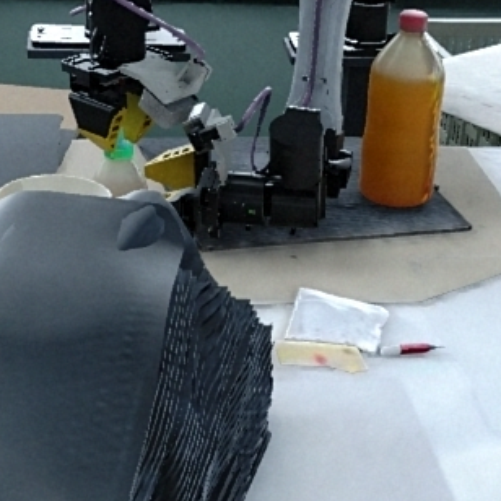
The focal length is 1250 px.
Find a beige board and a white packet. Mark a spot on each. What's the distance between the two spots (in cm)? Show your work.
Beige board: at (423, 272), depth ~ 134.8 cm
White packet: at (311, 337), depth ~ 120.7 cm
Gap across the image ~ 13.8 cm
Depth gap = 134.8 - 120.7 = 14.1 cm
Total distance = sqrt(gap across the image**2 + depth gap**2) = sqrt(13.8**2 + 14.1**2) = 19.7 cm
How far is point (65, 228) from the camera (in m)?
0.945
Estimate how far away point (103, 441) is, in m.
0.743
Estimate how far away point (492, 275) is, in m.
1.355
